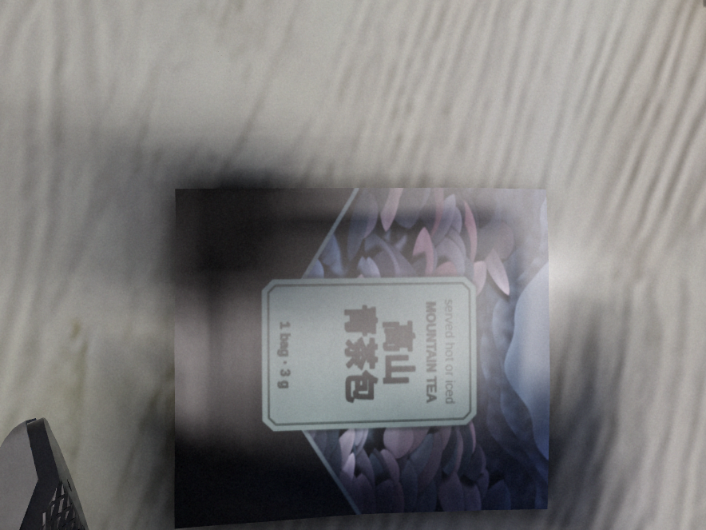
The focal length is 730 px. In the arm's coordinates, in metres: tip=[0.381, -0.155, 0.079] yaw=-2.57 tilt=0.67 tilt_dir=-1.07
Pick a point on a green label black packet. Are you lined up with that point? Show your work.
Green label black packet: at (397, 333)
Going straight down, the gripper lands at: (402, 339)
Offset right in the picture ≈ -0.002 m
Offset up in the picture ≈ 0.001 m
Picture right, in the arm's axes = (cos(yaw), sin(yaw)) = (cos(-2.57), sin(-2.57)) = (-0.841, -0.541)
Picture up, in the arm's axes = (-sin(yaw), cos(yaw)) = (0.541, -0.841)
Move = offset right × picture right + offset up × picture up = -0.002 × (-0.841, -0.541) + 0.001 × (0.541, -0.841) = (0.002, 0.000) m
Goal = tip + move = (0.381, -0.155) + (0.002, 0.000) = (0.383, -0.155) m
Length of the move = √(0.002² + 0.000²) = 0.002 m
Lined up (within 0.02 m)? 0.002 < 0.02, so yes
